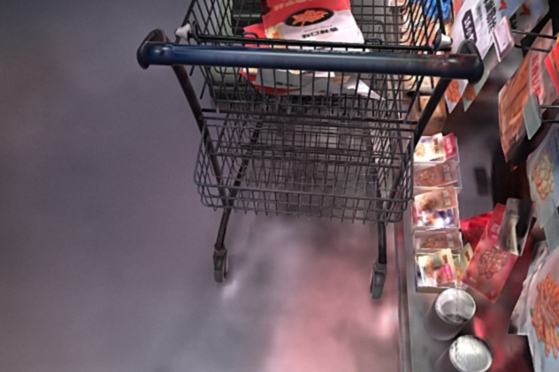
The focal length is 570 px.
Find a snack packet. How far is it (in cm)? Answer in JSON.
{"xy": [518, 219], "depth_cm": 118.7}
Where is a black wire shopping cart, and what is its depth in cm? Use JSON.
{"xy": [466, 61], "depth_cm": 74.8}
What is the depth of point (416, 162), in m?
1.65
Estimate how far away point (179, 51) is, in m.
0.81
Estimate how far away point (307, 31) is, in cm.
112.4
